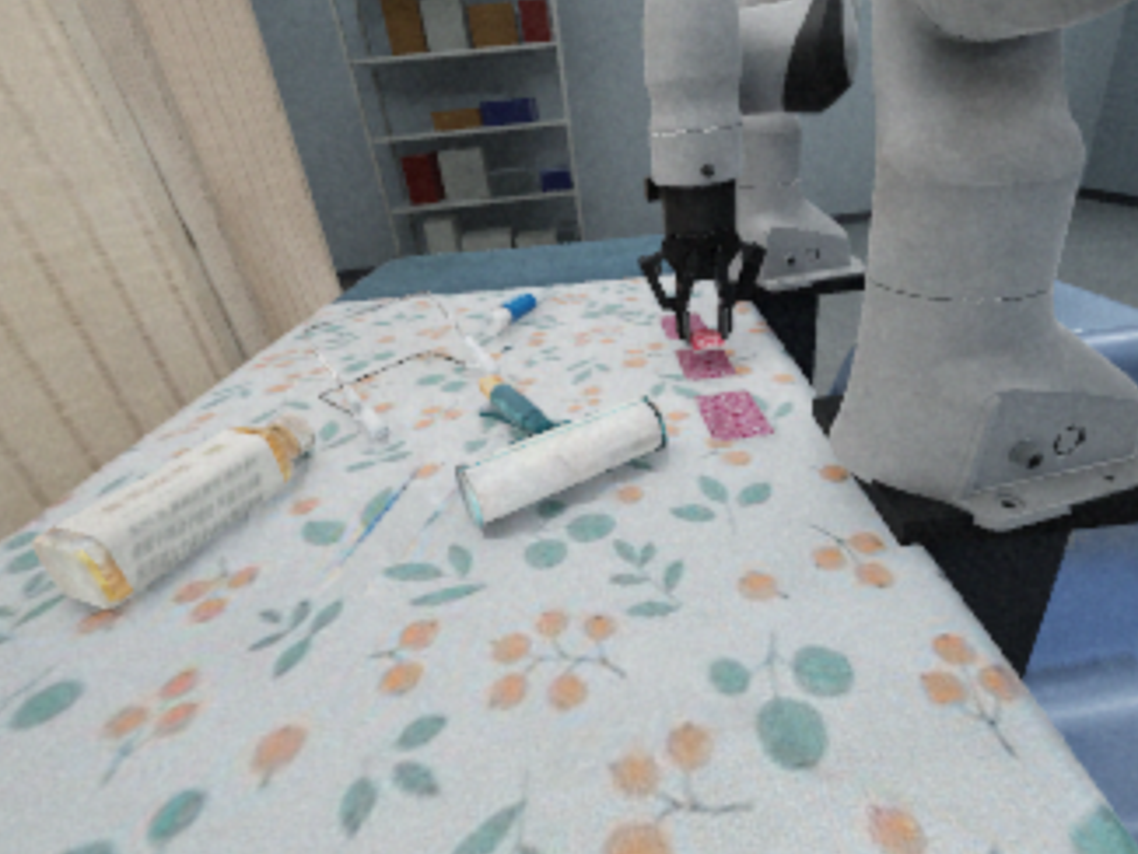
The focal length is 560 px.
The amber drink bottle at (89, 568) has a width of 2.7 inches.
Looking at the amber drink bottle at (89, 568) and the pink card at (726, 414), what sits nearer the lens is the amber drink bottle.
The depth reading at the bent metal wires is 21.9 inches.
